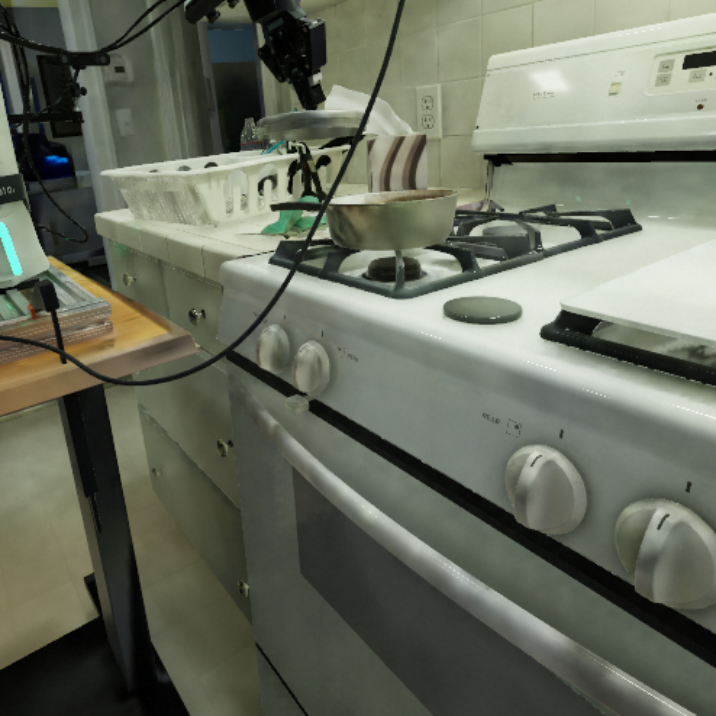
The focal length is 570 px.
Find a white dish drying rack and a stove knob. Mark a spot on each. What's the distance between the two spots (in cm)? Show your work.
White dish drying rack: pixel (148, 193), depth ~ 112.3 cm
Stove knob: pixel (555, 497), depth ~ 35.7 cm
Difference across the image ~ 53.6 cm
Depth difference = 112.3 - 35.7 = 76.6 cm
Straight-line distance = sqrt(difference across the image**2 + depth difference**2) = sqrt(53.6**2 + 76.6**2) = 93.5 cm
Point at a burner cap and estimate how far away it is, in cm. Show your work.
Location: (505, 309)
Edge pixels: (442, 310), (522, 310)
Size in the image = 522 - 442 = 80 px
Actual size ~ 6.6 cm
Distance = focal length * actual size / size in the image = 570 * 6.6 / 80 = 47.0 cm
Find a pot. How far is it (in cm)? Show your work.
Location: (374, 222)
Edge pixels: (326, 220), (453, 220)
Size in the image = 453 - 326 = 127 px
Actual size ~ 14.7 cm
Distance = focal length * actual size / size in the image = 570 * 14.7 / 127 = 66.0 cm
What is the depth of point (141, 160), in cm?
246.4
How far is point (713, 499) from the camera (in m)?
0.299
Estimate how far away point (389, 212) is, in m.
0.618
